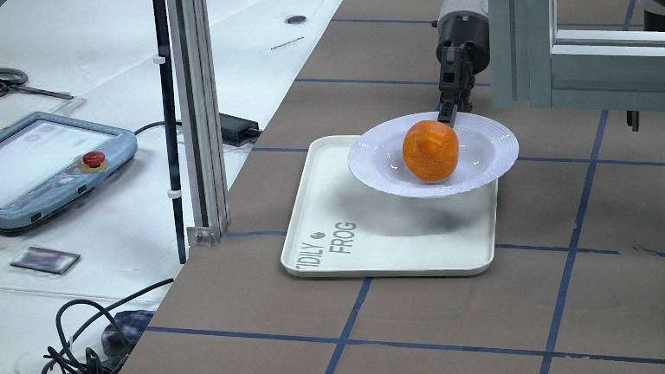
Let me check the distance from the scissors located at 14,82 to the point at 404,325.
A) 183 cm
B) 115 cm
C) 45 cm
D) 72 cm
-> B
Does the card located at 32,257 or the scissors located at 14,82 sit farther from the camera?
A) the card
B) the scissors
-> B
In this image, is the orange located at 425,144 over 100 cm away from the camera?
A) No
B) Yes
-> B
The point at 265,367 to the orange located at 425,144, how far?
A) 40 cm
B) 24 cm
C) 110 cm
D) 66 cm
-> A
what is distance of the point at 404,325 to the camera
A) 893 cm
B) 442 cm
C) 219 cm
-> C
